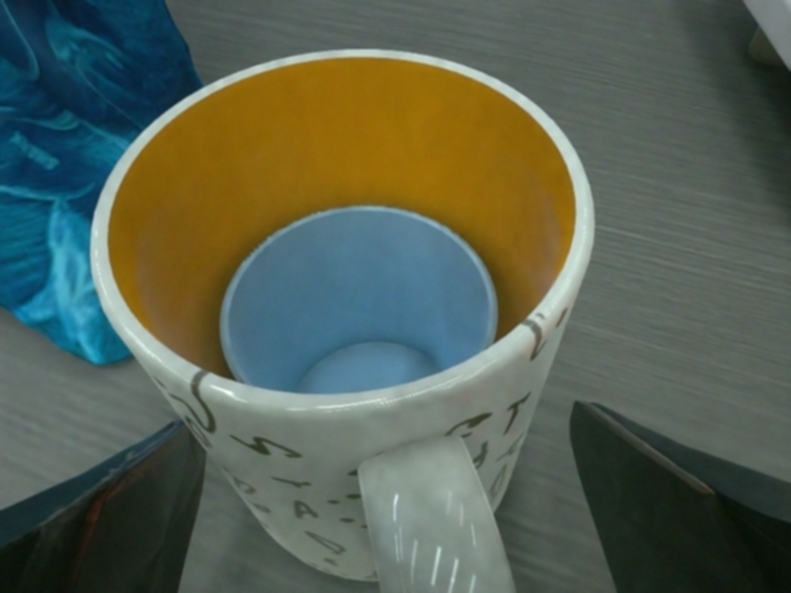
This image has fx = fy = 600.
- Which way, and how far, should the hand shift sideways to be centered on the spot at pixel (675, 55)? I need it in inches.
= 6.6 to the right
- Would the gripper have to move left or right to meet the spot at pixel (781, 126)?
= right
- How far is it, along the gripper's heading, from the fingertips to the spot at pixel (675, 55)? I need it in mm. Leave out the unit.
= 245
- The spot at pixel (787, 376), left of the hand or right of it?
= right
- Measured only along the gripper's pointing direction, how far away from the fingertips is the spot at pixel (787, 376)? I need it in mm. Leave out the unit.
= 46
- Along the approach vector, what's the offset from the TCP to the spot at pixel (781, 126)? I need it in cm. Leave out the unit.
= 18.1
